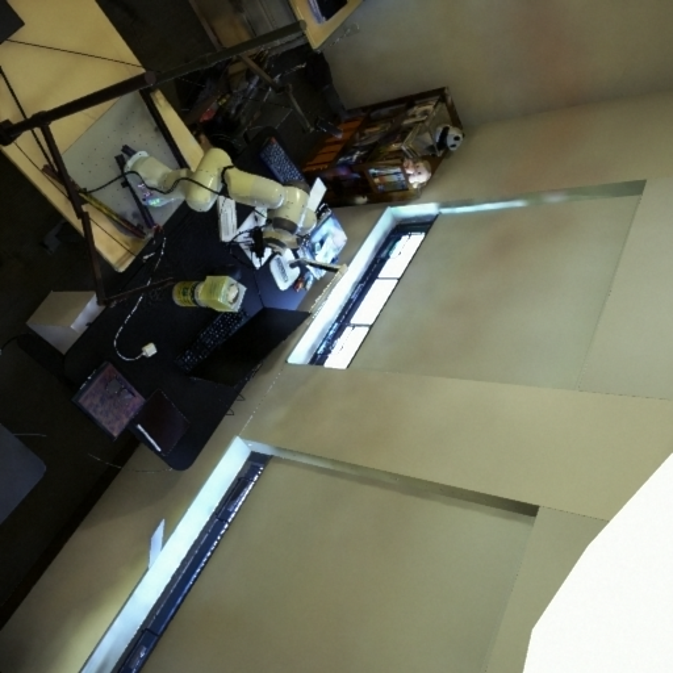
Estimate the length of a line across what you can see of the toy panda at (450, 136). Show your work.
Physical size ≈ 17.7 cm
Endpoints: (435, 138), (465, 135)
Size in the image = √((465 - 435)² + (138 - 135)²) = 30 px
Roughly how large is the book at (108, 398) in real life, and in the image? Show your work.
Physical size ≈ 24.4 cm
Endpoints: (88, 378), (129, 420)
Size in the image = √((129 - 88)² + (420 - 378)²) = 59 px
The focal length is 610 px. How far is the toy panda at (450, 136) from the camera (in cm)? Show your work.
Depth = focal length · physical size / size in the image = 610 · 17.7 / 30 = 359.9 cm
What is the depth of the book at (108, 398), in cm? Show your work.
Depth = focal length · physical size / size in the image = 610 · 24.4 / 59 = 252.3 cm
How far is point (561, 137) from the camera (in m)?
3.470
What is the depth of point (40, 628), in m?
2.651
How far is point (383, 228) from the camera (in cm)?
376.0
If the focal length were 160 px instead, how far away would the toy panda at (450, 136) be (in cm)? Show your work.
Depth = focal length · physical size / size in the image = 160 · 17.7 / 30 = 94.4 cm
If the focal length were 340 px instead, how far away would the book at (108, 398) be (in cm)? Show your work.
Depth = focal length · physical size / size in the image = 340 · 24.4 / 59 = 140.6 cm
